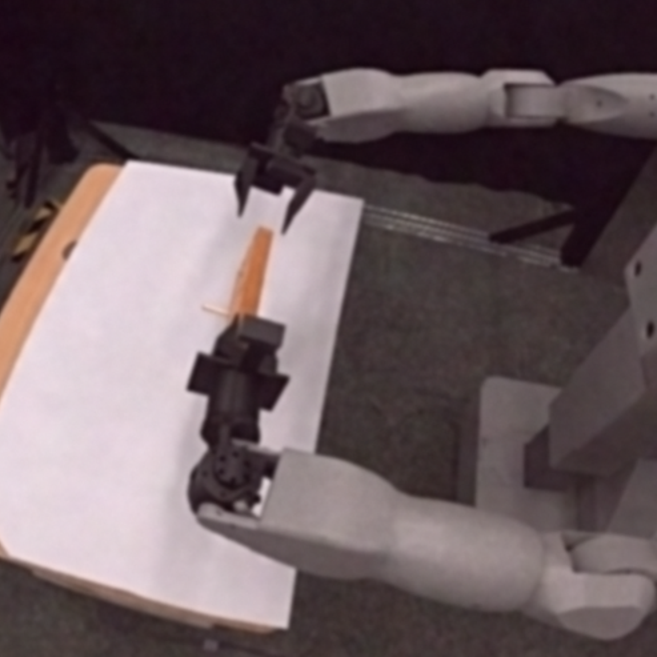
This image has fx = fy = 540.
Looking at point x=589, y=183 and point x=597, y=200, the camera sits closer to point x=597, y=200.
In camera coordinates, point x=555, y=259 has a depth of 6 feet.
Of point x=49, y=249 and point x=37, y=183, the one nearer the lens is point x=49, y=249.
